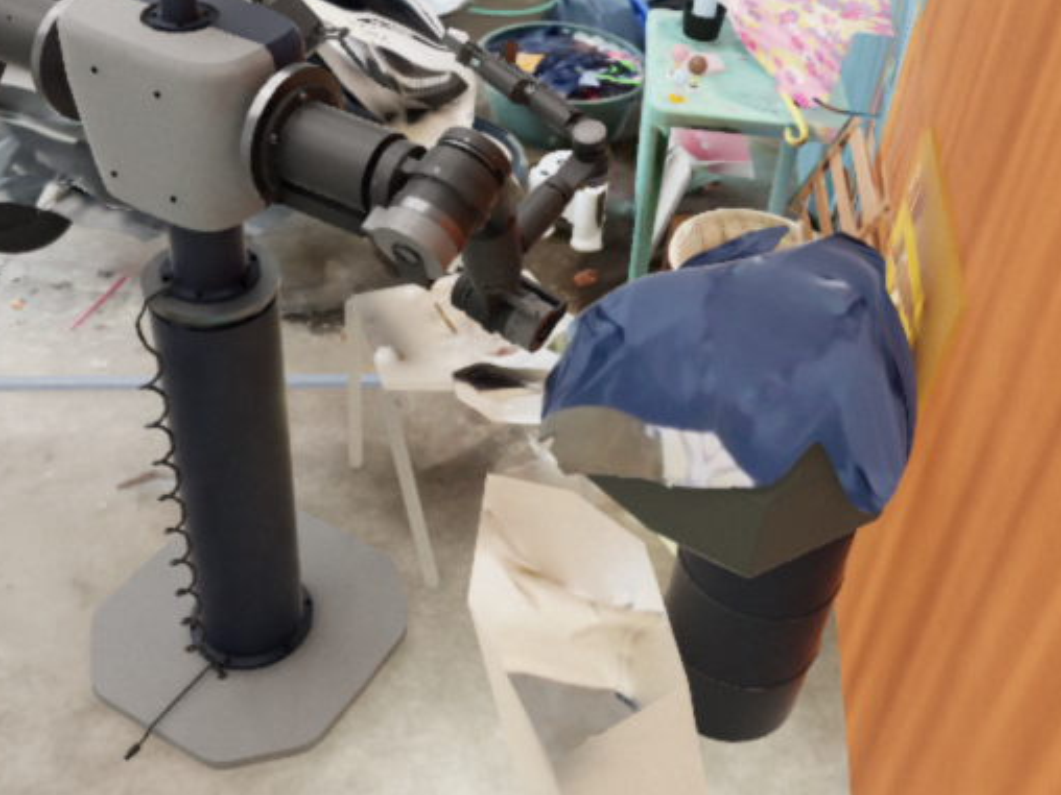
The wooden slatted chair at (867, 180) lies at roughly 2.39 m from the camera.
